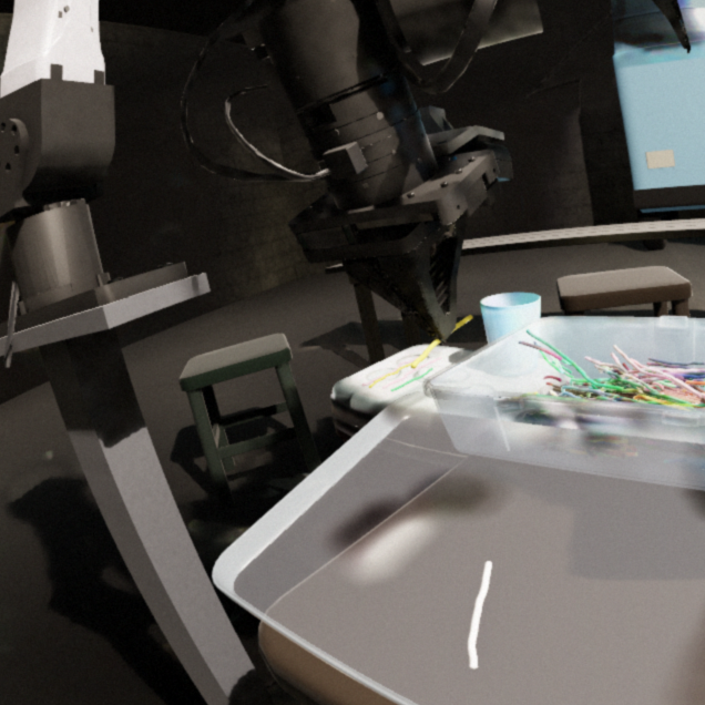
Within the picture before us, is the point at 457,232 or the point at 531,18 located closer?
the point at 531,18

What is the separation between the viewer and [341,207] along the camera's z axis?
272 millimetres

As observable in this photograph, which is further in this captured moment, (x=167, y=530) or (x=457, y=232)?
(x=167, y=530)

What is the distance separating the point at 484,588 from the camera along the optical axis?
210 millimetres

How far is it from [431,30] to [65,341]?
0.916 feet

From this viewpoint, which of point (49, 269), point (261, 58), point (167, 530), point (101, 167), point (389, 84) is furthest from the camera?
point (167, 530)

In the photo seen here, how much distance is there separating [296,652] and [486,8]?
0.949 ft

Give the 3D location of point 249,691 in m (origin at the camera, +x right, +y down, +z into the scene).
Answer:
(-0.103, 0.297, 0.419)

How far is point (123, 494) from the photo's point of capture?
0.351 m

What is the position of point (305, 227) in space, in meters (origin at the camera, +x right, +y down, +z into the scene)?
(-0.026, -0.066, 0.287)

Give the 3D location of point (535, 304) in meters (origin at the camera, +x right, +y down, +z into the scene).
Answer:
(0.208, -0.057, 0.597)

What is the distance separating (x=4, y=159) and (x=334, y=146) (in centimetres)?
21.4

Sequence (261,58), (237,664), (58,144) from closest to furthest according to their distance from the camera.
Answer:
(261,58)
(58,144)
(237,664)

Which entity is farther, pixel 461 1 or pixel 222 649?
pixel 222 649

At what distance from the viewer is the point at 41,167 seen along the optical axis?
0.285 metres

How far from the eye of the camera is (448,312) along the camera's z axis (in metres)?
0.318

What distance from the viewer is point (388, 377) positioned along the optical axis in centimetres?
70.5

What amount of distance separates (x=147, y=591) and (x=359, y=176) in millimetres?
342

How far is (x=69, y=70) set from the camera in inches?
11.31

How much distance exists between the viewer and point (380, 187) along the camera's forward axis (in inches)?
9.94

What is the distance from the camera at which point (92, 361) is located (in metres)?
0.342

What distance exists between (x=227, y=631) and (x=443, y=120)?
42.7cm

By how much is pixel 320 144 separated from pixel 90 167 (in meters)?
0.179
